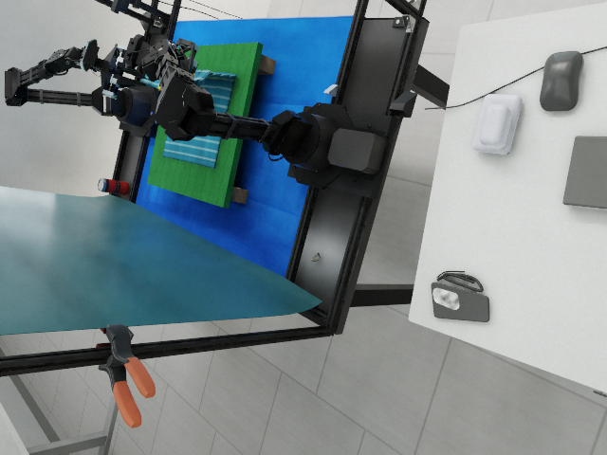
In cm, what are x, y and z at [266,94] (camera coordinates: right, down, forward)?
(-10.9, -38.9, 140.9)

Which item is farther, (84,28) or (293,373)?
(293,373)

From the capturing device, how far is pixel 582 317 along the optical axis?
83.1cm

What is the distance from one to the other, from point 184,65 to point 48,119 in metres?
1.071

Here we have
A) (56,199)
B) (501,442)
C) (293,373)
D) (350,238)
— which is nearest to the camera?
(350,238)

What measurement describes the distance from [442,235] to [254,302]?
1.457 ft

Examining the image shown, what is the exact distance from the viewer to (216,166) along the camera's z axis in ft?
4.525

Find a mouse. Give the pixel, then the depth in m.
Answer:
[563, 79], 0.852 m

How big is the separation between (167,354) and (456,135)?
0.717m

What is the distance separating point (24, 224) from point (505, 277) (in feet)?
3.860

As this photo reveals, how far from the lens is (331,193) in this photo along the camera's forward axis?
3.976ft

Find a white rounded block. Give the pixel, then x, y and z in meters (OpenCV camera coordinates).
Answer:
(505, 117), at (0.368, -0.202, 0.883)

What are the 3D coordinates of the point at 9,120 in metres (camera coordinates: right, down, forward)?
(-1.124, -0.407, 1.844)

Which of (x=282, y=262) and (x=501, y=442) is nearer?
(x=282, y=262)

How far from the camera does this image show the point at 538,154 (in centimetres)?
90.4

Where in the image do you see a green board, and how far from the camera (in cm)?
(164, 177), 155.9 cm

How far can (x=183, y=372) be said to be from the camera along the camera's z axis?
2784 millimetres

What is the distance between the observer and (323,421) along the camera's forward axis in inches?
81.85

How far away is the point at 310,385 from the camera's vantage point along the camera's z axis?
214.6 centimetres

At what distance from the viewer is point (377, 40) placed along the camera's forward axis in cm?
115.8
